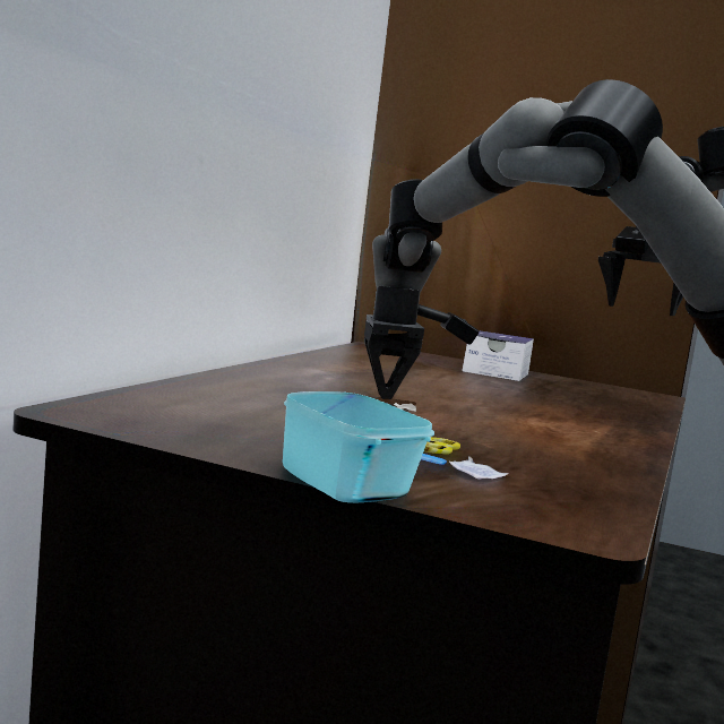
Q: Let me know the depth of the turquoise plastic box at (x=381, y=449). Report lengths in millimetres. Don't use digits.
A: Six hundred eighty-four millimetres.
Q: Let me know the depth of the spot at (x=488, y=430). Report lengths in millimetres. Don't use digits.
A: One thousand thirty millimetres.
Q: Let me know the depth of the white packet at (x=472, y=470). Report lengths in millimetres. Don't use digits.
A: Eight hundred twenty millimetres.
